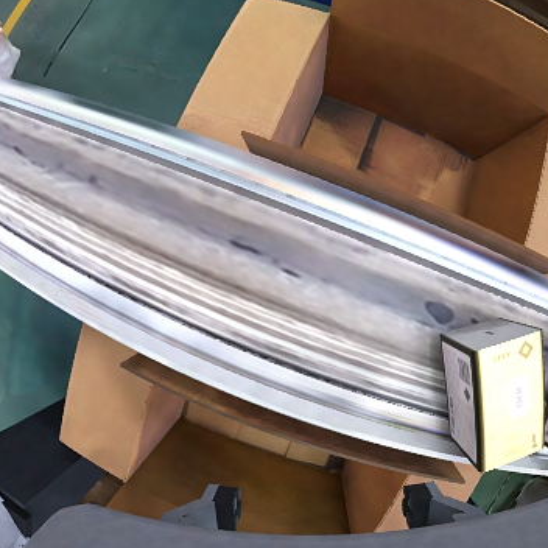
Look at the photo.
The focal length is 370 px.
The range offset of the point at (481,156) beyond the pale yellow packet near (500,382) is 372 millimetres.
The depth of the point at (119,380) is 441 millimetres.
From the lens, the point at (158,309) is about 351 millimetres away.
Looking through the camera, the point at (545,84) is about 340 millimetres away.
The point at (323,162) sits 294 millimetres from the camera.
The image puts the point at (519,100) at a depth of 394 millimetres.
